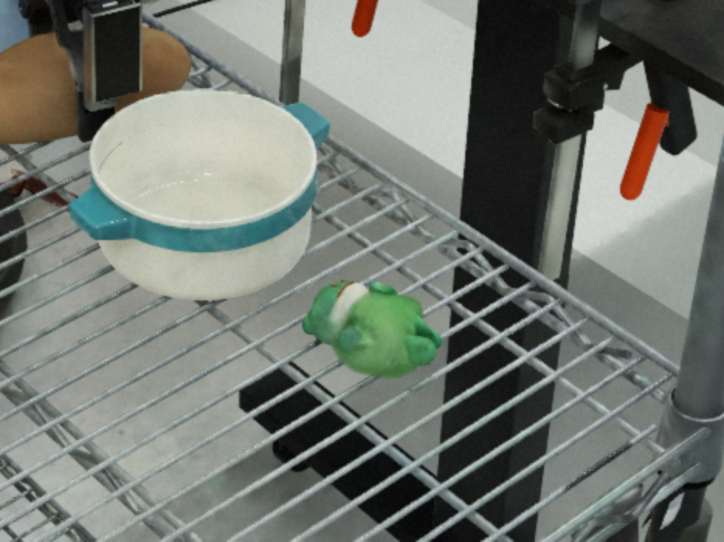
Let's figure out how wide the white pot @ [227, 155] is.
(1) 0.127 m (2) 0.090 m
1
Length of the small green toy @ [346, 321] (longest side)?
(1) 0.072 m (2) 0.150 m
1
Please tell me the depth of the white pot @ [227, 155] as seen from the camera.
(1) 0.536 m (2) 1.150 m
2
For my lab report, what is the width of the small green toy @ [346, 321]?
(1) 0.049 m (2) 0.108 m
1
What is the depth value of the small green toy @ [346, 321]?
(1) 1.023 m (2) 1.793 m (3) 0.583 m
1
